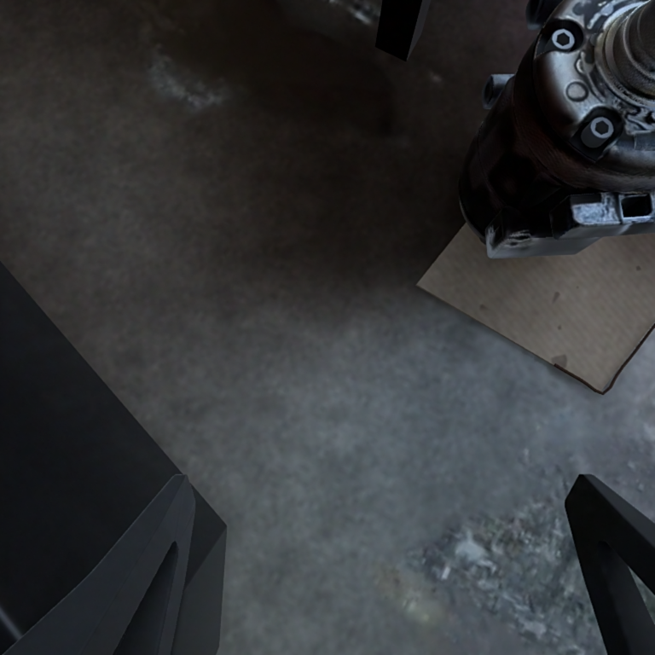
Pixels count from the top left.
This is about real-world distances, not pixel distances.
| distance between the point at x=562, y=67 and the point at x=497, y=262 | 19.0 cm |
| sensor-to-point at x=586, y=78 distance | 23.8 cm |
| the point at x=562, y=67 or the point at x=137, y=475 nearer camera | the point at x=562, y=67 |
| range to the point at x=519, y=251 | 34.3 cm |
| the point at x=53, y=603 camera distance | 16.6 cm |
| the point at x=497, y=262 range from camera | 40.9 cm |
